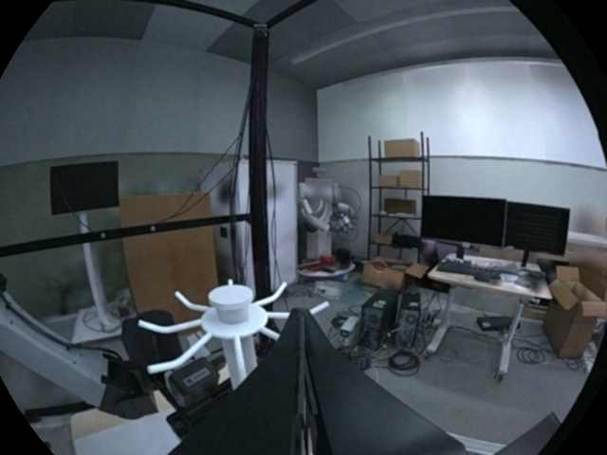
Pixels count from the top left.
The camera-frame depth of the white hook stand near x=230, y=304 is 11 cm.
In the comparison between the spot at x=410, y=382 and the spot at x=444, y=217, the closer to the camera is the spot at x=410, y=382.
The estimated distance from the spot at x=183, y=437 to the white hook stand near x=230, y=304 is 19 cm.
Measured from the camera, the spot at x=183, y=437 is 14 cm away.
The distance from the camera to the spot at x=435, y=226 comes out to 147 cm.
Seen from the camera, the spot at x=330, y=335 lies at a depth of 172 cm.
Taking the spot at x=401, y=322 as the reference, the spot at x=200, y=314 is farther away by 25 cm.
